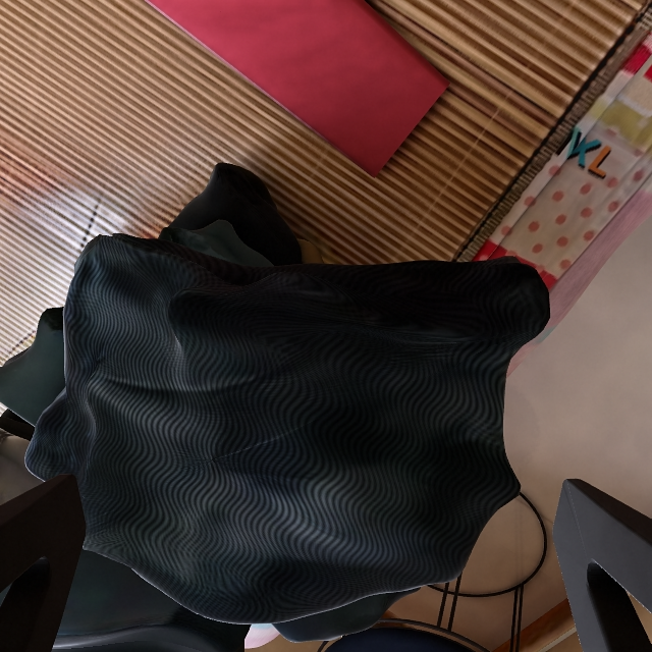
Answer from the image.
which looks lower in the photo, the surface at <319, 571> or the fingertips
The surface at <319, 571> is lower in the photo.
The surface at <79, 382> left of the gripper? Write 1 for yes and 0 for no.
1
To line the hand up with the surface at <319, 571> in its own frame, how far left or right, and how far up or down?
To line the gripper up with the surface at <319, 571> in its own frame, it should move 0.003m left and 0.208m down.
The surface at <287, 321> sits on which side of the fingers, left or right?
For the surface at <287, 321>, it's left.
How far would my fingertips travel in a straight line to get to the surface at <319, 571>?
About 0.271m.
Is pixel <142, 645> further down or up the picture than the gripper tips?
In the picture, pixel <142, 645> appears further down.
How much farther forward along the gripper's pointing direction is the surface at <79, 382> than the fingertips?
Around 0.249m forward.
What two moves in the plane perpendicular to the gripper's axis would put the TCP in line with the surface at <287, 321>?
It's 0.018m left and 0.046m down in the gripper's frame.
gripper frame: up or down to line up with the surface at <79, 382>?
In gripper coordinates, the vertical direction toward the surface at <79, 382> is down.
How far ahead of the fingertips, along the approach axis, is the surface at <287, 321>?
Something like 0.178m.
